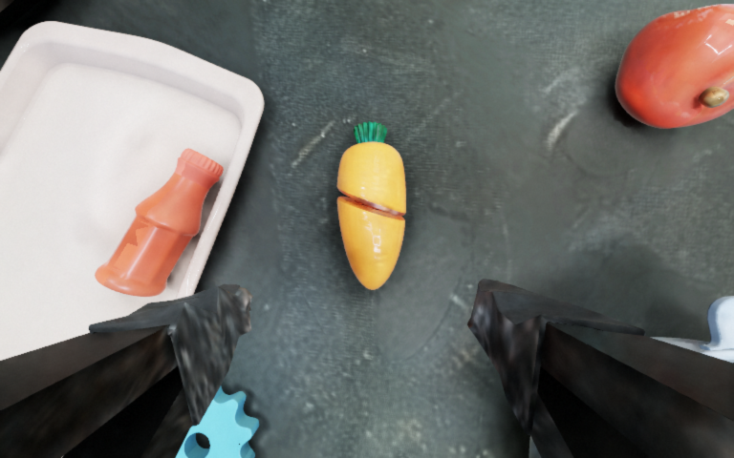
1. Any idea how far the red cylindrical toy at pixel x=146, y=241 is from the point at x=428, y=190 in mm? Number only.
144
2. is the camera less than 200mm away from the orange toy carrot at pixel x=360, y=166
yes
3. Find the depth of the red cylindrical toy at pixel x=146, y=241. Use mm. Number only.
125
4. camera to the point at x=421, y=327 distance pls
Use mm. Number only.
147
